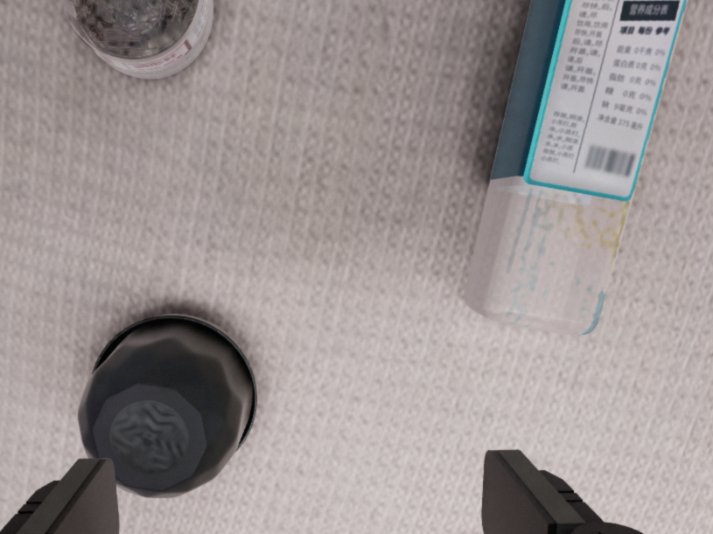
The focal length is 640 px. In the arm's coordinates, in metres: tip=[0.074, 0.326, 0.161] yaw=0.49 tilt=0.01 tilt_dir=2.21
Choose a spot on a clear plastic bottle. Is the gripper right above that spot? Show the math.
Clear plastic bottle: at (565, 263)
Spot straight below the gripper: (297, 338)
Gap right in the image ≈ 0.112 m
Gap up in the image ≈ 0.040 m
Image right, in the arm's axes = (cos(yaw), sin(yaw)) = (cos(0.49), sin(0.49)) = (0.882, 0.471)
Image up, in the arm's axes = (-sin(yaw), cos(yaw)) = (-0.471, 0.882)
Move = gap right · image right + gap up · image up = 0.112 · (0.882, 0.471) + 0.040 · (-0.471, 0.882) = (0.080, 0.088) m
Target = tip + move = (0.074, 0.326) + (0.080, 0.088) = (0.154, 0.414) m
Distance to move = √(0.080² + 0.088²) = 0.119 m
Lined up (within 0.02 m)? 0.119 ≥ 0.02, so no
